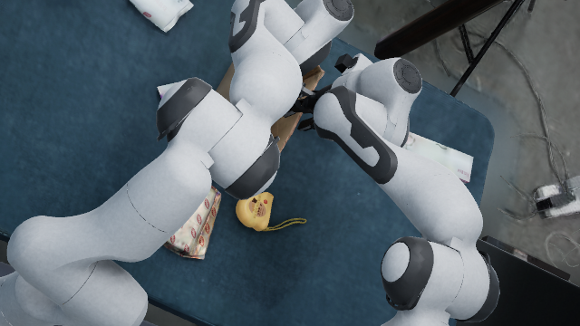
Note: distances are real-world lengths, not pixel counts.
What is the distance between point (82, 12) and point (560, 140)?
6.668 feet

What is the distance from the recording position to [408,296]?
282.6 cm

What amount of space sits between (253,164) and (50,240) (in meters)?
0.345

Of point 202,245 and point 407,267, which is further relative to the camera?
point 202,245

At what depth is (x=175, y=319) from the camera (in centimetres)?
418.2

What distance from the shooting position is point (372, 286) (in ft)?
11.771

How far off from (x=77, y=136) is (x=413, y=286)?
814mm

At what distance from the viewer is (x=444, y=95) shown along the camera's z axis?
3.831 metres

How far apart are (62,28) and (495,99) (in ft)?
6.162

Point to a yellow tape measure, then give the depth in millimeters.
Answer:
[248, 212], 3431 millimeters

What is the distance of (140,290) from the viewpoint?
9.372 feet

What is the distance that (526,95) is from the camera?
4999mm

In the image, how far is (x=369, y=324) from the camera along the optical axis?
11.677 feet

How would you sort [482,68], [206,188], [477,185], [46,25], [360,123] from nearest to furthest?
[206,188], [360,123], [46,25], [477,185], [482,68]

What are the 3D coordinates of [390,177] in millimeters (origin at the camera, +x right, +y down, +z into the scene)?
(170, 25, 2976)

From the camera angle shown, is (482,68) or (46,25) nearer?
(46,25)

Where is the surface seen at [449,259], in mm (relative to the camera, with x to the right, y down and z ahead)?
(259, 157, 2847)

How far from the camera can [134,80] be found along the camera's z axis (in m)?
3.407
